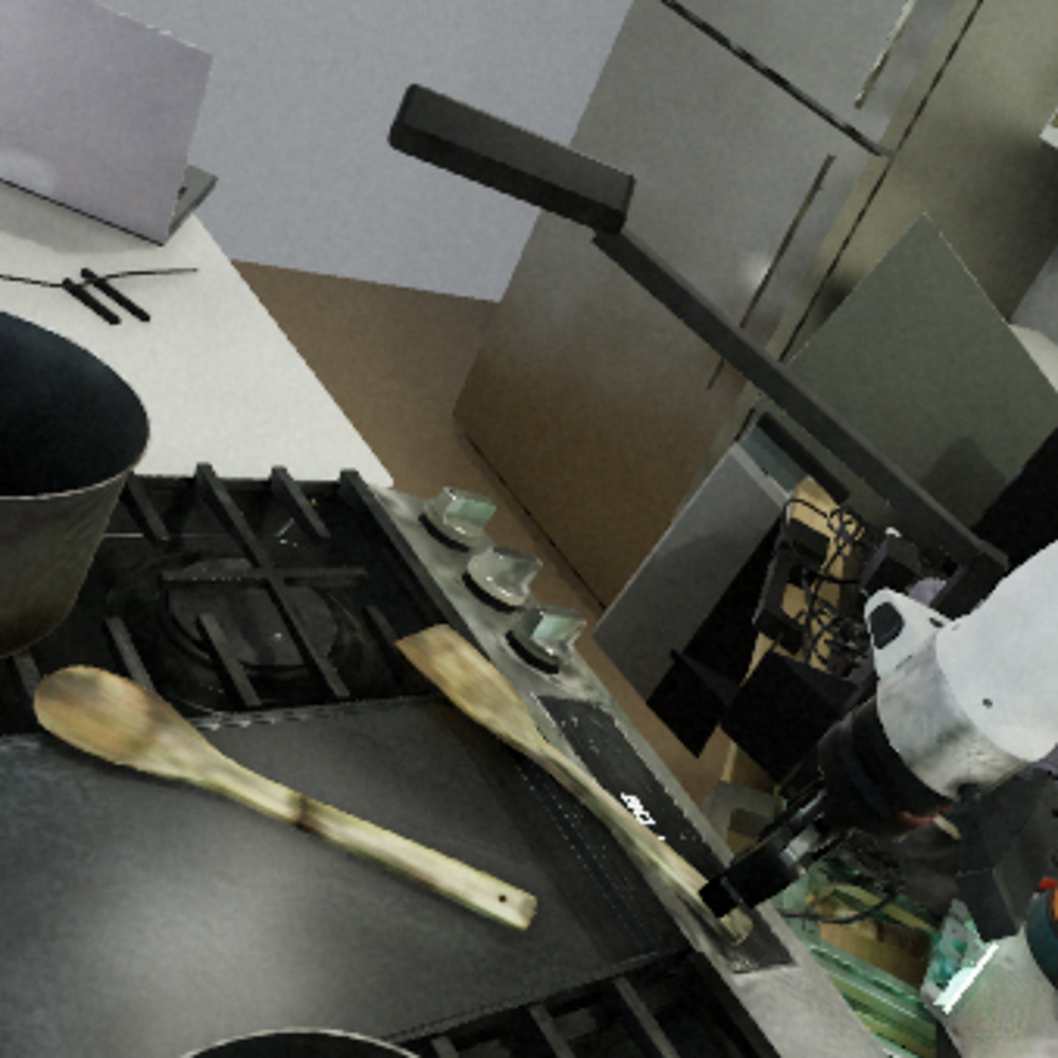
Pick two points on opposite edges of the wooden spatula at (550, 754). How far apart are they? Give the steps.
Real size ≈ 29.5 cm
Edges: (419, 633), (746, 936)
Apparent size = √((746 − 419)² + (936 − 633)²) = 446 px
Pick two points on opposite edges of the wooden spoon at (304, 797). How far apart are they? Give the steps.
Real size ≈ 27.9 cm
Edges: (37, 686), (508, 883)
Apparent size = √((508 − 37)² + (883 − 686)²) = 511 px
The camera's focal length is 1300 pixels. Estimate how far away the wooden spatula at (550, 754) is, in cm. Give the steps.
Distance = focal length × real size / apparent size = 1300 × 29.5 / 446 = 86.0 cm
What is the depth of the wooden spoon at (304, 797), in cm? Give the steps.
Distance = focal length × real size / apparent size = 1300 × 27.9 / 511 = 71.0 cm
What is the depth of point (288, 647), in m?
0.883
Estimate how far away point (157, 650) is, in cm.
83.9
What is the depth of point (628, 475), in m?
2.742
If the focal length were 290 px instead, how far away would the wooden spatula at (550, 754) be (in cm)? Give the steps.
Distance = focal length × real size / apparent size = 290 × 29.5 / 446 = 19.2 cm
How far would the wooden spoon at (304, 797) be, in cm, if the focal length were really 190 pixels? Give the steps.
Distance = focal length × real size / apparent size = 190 × 27.9 / 511 = 10.4 cm
